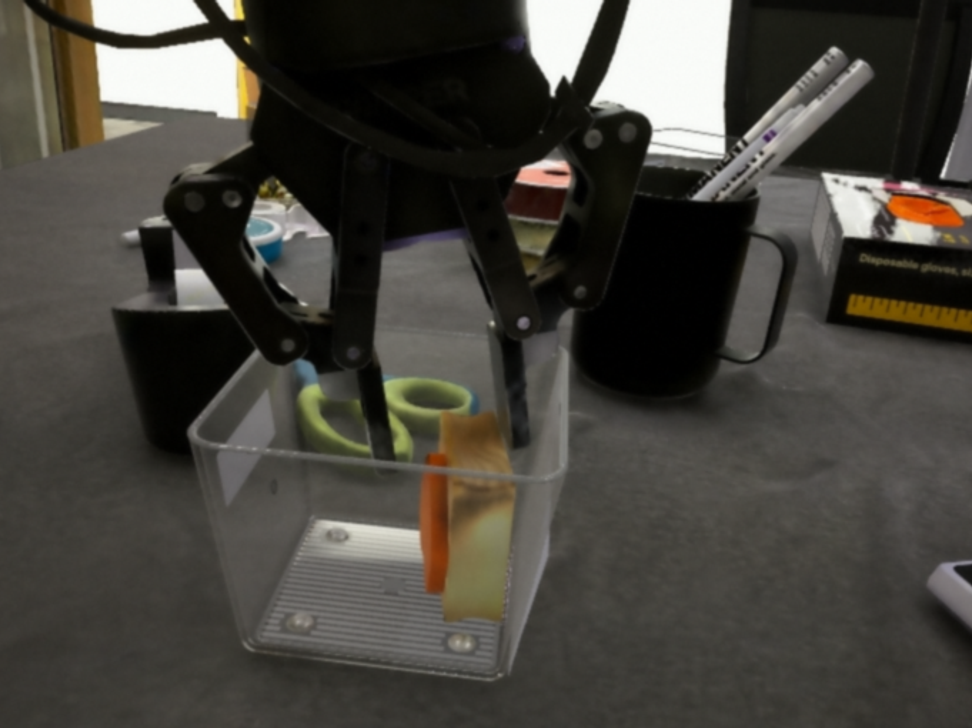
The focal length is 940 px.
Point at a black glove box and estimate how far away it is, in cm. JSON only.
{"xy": [858, 249], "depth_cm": 58.7}
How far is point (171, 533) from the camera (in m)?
0.344
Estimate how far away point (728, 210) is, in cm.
42.8
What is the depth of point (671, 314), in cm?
44.7
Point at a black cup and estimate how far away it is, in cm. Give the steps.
Pixel: (684, 313)
Endpoints: (653, 399), (715, 201)
Size in pixels = √((715 - 653)² + (399 - 201)²) = 207 px
Physical size ≈ 10.1 cm
Distance = focal length × physical size / size in pixels = 940 × 10.1 / 207 = 45.9 cm
